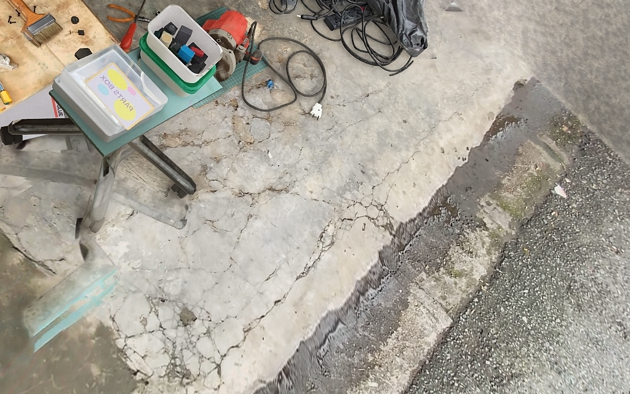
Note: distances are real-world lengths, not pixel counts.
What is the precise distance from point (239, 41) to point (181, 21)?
0.571 m

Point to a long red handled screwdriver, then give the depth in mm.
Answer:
[127, 43], 2393 mm

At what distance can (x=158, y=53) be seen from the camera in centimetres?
192.9

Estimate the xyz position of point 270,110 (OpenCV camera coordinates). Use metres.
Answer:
(-0.157, -0.304, 2.600)

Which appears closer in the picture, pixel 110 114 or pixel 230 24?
pixel 110 114

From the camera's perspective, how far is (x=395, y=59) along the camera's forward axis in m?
2.966

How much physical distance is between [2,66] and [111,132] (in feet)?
1.456

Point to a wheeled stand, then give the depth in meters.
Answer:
[108, 158], 2.141 meters

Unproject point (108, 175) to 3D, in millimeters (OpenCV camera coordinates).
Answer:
(-596, -61, 2131)

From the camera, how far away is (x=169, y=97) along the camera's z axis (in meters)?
2.003

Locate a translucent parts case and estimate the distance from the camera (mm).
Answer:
(106, 90), 1825 mm

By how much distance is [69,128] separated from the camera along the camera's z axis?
2.122 meters

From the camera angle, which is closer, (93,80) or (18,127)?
(93,80)

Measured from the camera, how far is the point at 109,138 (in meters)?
1.851

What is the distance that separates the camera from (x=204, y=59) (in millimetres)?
1970

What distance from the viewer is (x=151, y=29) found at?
1.880 m

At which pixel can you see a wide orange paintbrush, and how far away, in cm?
[44, 23], 211.6 cm

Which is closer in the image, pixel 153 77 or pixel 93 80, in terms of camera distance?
pixel 93 80

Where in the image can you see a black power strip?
(352, 15)

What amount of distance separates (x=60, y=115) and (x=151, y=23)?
1.768 ft

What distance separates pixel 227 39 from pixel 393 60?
2.544 ft

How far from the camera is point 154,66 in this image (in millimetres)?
1976
